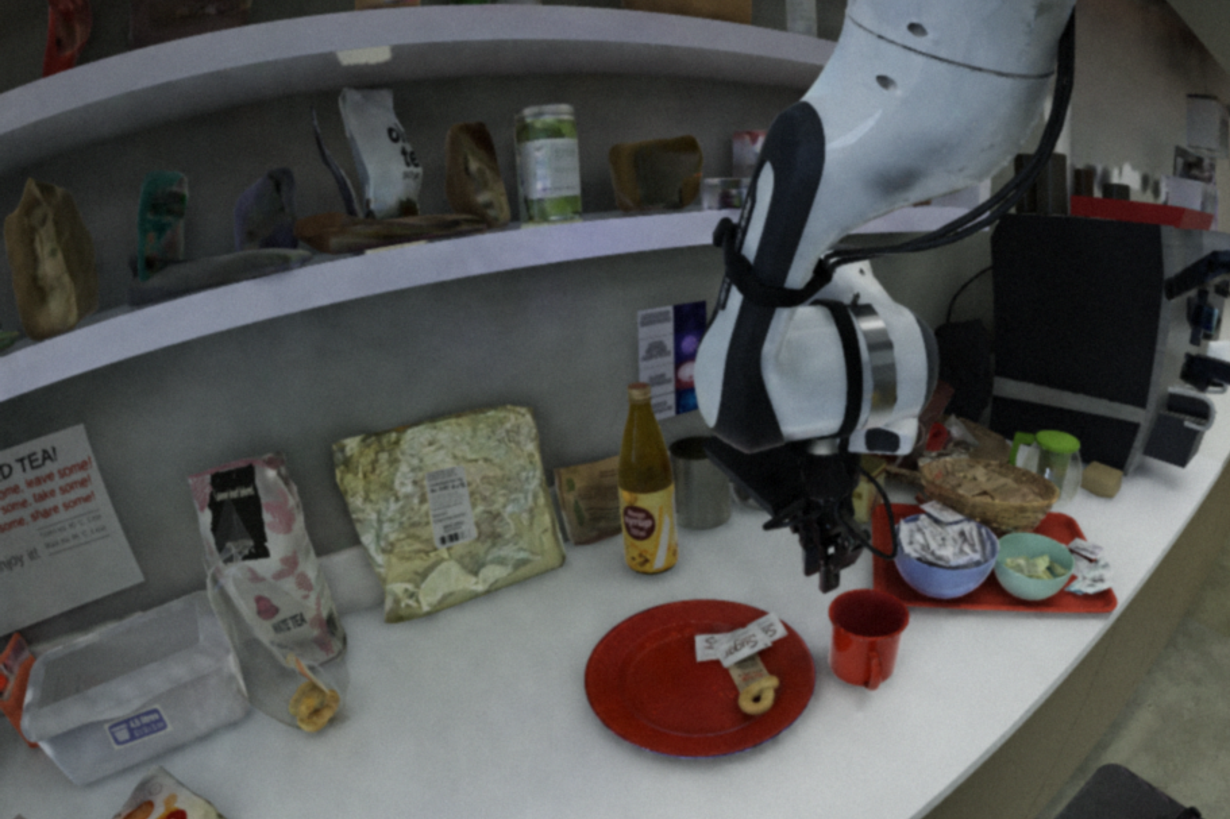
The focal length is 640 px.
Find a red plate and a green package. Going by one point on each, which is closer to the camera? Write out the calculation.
Red plate: at (656, 683), depth ≈ 69.4 cm
Green package: at (161, 230), depth ≈ 45.1 cm
Comparison: 45.1 < 69.4
Closer: green package
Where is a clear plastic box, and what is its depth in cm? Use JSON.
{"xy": [178, 691], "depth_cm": 52.9}
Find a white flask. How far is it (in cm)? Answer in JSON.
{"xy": [806, 6], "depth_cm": 72.2}
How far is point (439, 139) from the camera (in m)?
0.699
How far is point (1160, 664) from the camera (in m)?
1.696
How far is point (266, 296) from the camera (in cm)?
48.7
